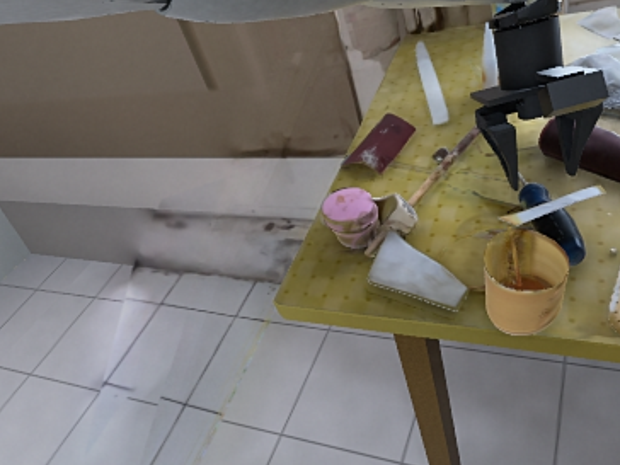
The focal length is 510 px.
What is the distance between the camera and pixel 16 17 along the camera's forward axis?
11.61 inches

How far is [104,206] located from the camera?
6.341 ft

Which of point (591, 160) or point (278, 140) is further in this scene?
point (278, 140)

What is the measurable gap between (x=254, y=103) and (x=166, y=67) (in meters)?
0.253

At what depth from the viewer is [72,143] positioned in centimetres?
173.0

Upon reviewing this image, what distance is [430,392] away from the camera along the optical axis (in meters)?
0.747

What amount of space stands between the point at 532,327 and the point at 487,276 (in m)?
0.064

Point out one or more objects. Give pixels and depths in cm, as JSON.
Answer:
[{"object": "amber cup", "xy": [539, 266], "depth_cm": 47.5}, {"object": "wooden stick", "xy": [450, 157], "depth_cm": 66.2}]

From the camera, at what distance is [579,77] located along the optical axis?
1.284 feet

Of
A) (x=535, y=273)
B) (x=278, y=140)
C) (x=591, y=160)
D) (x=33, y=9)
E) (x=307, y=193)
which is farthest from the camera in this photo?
(x=307, y=193)

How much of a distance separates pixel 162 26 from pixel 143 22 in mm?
53

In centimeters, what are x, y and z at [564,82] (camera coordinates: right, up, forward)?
(19.8, 11.6, 39.3)

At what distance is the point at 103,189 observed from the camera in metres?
1.854

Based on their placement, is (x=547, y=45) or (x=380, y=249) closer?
(x=547, y=45)

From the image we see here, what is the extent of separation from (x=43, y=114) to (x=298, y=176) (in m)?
0.890

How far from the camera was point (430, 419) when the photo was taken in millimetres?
811

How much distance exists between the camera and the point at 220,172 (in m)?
1.554

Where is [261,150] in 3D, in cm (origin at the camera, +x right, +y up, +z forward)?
(-13.4, 22.8, 143.0)
